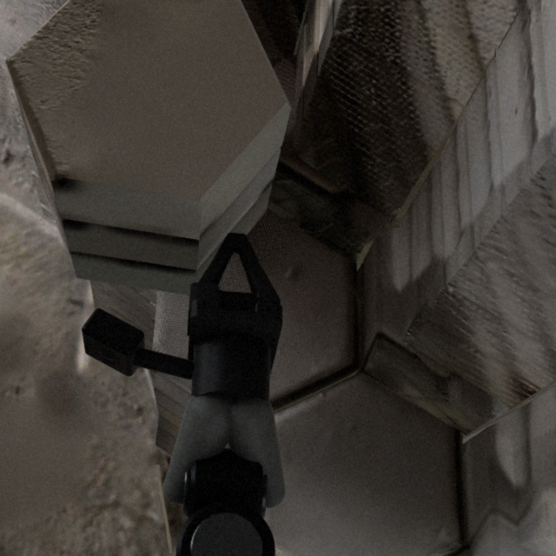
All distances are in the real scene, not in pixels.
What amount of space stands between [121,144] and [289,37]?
27.3cm

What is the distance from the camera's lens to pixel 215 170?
0.739 meters

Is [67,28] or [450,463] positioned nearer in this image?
[67,28]

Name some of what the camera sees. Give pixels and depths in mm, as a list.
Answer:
- hexagonal block (133, 115): 747 mm

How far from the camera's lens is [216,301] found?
678 millimetres

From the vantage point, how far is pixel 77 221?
2.608 feet

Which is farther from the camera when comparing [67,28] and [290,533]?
[290,533]

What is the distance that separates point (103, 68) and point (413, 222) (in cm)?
29.4

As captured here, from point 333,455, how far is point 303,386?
0.231 feet

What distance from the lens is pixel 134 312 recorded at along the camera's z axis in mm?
1254

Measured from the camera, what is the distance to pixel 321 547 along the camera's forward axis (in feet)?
2.861

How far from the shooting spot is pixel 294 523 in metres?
0.876

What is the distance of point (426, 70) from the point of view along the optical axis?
68.6cm

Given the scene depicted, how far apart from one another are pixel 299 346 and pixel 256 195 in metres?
0.156

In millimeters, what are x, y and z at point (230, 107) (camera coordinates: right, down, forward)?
(-37, -134, 759)

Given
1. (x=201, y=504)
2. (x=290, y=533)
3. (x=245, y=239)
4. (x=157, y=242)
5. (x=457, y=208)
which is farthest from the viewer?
(x=290, y=533)

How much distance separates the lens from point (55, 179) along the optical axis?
2.378 feet

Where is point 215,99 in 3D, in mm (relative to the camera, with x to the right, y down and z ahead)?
(-50, -141, 760)
